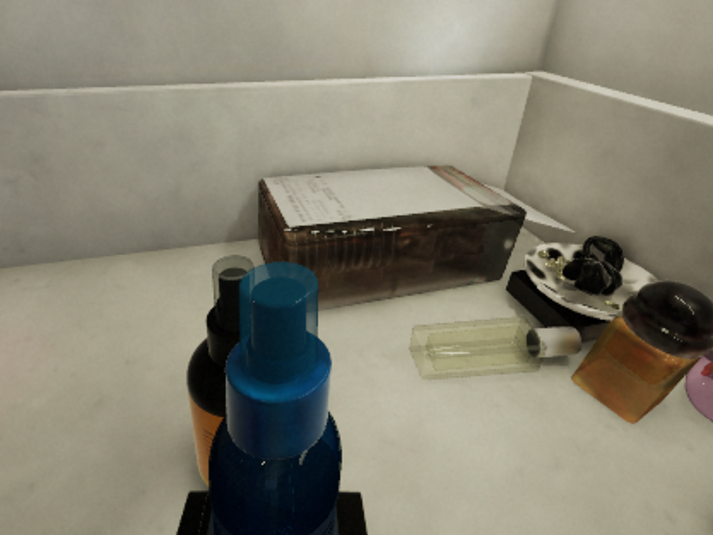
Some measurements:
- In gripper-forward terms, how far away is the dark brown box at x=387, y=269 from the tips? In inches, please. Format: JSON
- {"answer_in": 9.2}
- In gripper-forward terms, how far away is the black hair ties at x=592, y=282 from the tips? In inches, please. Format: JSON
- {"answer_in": 8.1}
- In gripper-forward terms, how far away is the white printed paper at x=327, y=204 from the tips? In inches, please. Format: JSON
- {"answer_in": 10.4}
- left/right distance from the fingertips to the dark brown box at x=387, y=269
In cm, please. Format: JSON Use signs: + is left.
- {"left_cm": -7.5}
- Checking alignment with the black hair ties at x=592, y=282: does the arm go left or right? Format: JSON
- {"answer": "right"}
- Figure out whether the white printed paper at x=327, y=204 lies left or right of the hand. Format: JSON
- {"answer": "right"}
